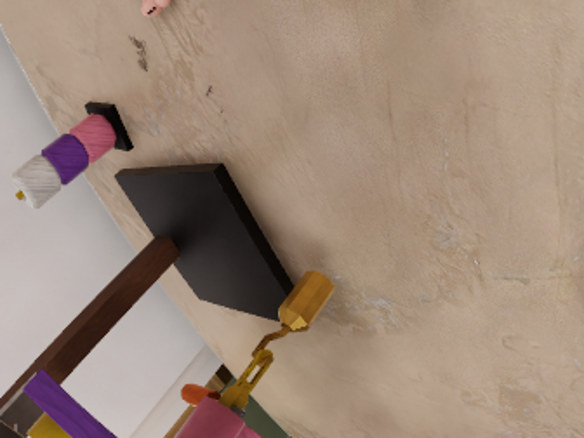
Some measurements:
How far into the scene is the stand near [226, 232], counting from the camera in metres? -> About 0.412 m.
Tell me the distance between pixel [579, 435] and the purple cylinder near [63, 155]. In metres, please. -> About 0.551 m.
Seen from the camera, which is farther off, the purple cylinder near [63, 155] or pixel [560, 374]? -> The purple cylinder near [63, 155].
Say which is more distant from the camera: pixel [579, 435] or pixel [378, 136]. -> Pixel [579, 435].
Depth check: which is nearer the camera, pixel [480, 402] or pixel [47, 303]? -> Pixel [480, 402].
Estimate, in the real 3D scene, the distance from pixel [517, 228] to the stand near [226, 232]. In metres, please. -> About 0.249 m.
